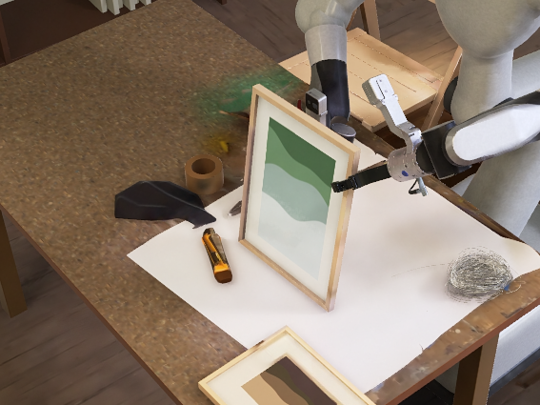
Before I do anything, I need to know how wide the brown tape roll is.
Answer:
about 0.09 meters
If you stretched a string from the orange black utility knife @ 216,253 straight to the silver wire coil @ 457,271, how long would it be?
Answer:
about 0.49 meters
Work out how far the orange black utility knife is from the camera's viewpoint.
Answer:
about 2.28 meters
